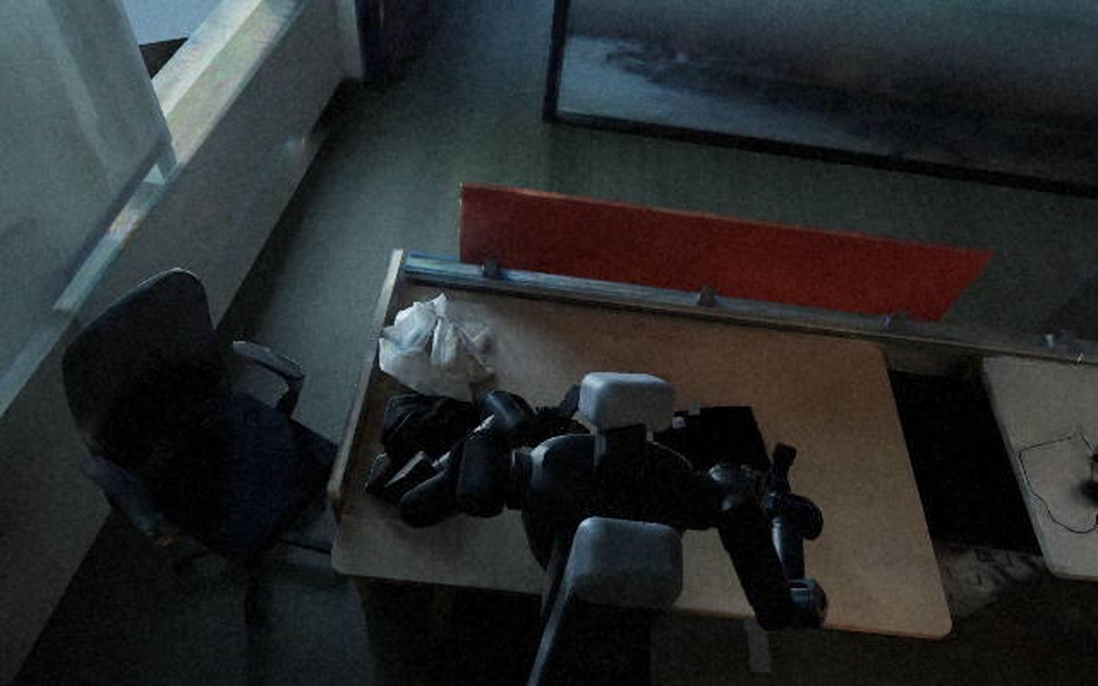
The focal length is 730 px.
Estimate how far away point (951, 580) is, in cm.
233.2
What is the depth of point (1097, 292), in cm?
218.4
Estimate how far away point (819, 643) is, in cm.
248.0
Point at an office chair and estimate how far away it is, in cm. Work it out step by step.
Position in the image: (162, 354)
Edge pixels: (131, 519), (290, 360)
Apparent size = sqrt((290 - 131)**2 + (519 - 360)**2) = 225 px
True size ~ 56.6 cm
Distance = focal length * true size / apparent size = 730 * 56.6 / 225 = 183.6 cm
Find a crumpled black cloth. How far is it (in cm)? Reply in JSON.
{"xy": [393, 417], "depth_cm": 193.5}
